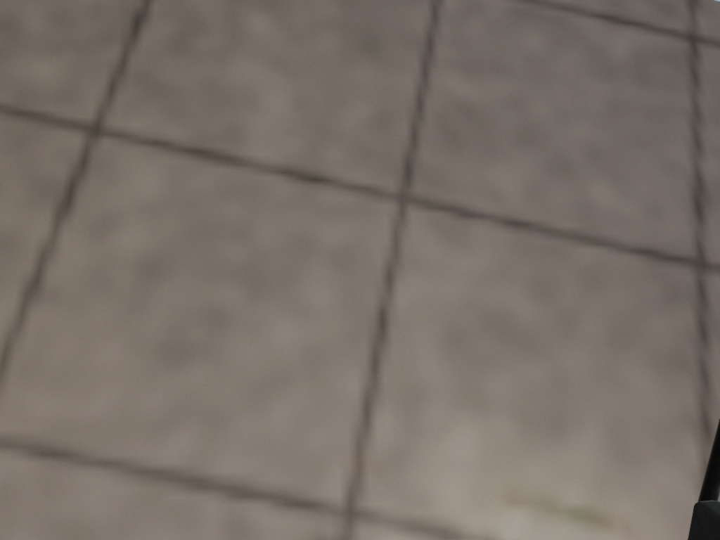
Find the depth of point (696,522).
4.2 inches
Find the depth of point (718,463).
13.6 inches
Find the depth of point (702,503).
4.1 inches
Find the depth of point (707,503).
4.1 inches
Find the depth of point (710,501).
4.1 inches
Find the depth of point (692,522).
4.2 inches
